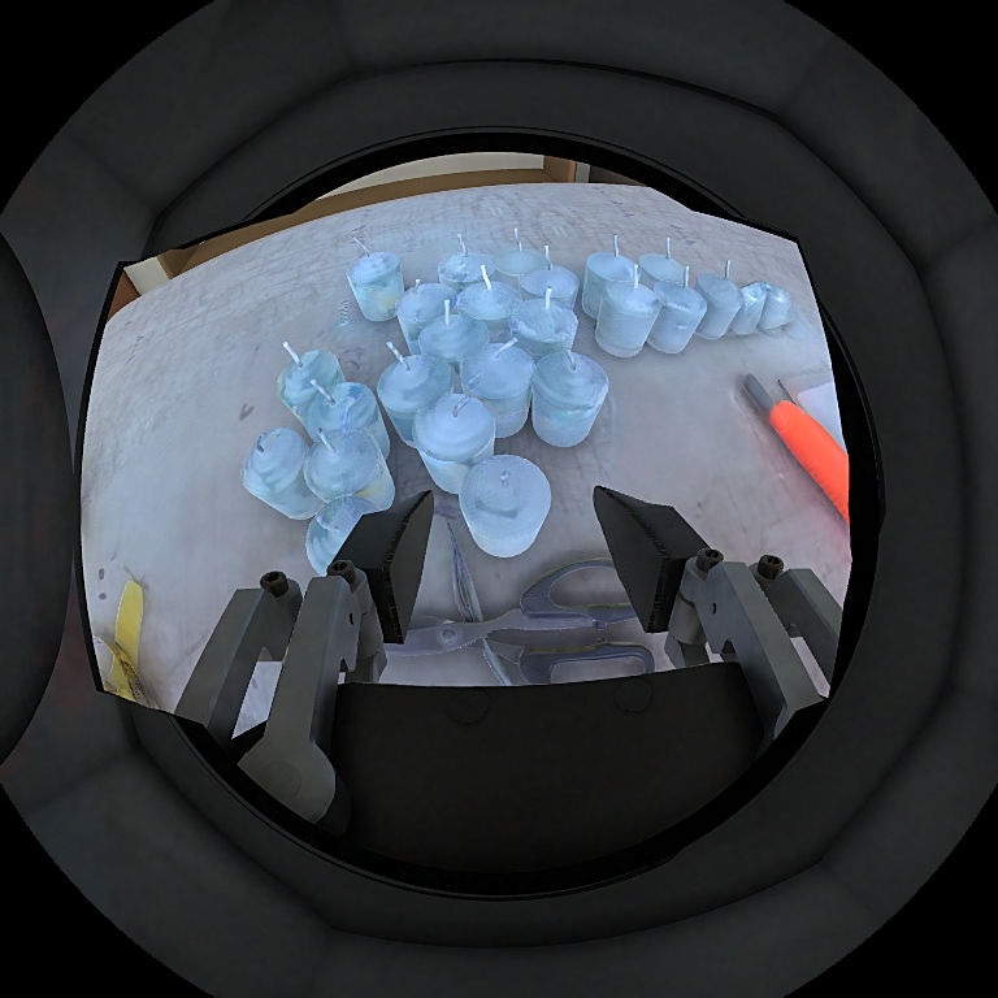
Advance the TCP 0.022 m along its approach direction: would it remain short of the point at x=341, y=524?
Nope.
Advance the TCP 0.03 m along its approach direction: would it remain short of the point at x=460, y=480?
Yep.
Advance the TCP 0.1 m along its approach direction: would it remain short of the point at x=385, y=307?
Yep.
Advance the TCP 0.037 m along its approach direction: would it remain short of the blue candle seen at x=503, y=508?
Nope.
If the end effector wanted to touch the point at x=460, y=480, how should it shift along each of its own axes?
It's 2.2 cm left, 1.3 cm down and 5.2 cm forward.
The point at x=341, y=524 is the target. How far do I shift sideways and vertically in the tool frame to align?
Go 6.8 cm left and 1.7 cm down.
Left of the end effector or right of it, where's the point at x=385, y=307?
Left for the point at x=385, y=307.
